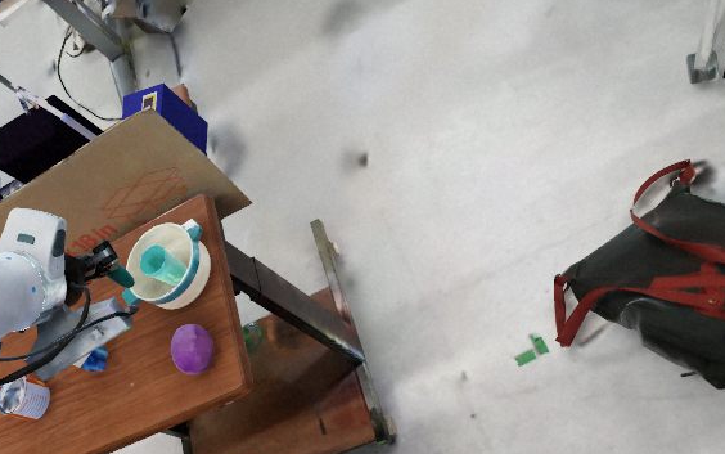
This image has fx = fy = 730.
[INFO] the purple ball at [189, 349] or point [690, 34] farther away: point [690, 34]
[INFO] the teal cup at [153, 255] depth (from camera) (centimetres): 108
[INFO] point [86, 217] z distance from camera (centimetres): 118
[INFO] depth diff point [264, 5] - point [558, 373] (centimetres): 82
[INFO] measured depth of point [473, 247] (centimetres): 178
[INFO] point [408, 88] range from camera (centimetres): 204
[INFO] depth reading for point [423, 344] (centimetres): 173
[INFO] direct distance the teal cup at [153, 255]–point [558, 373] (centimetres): 92
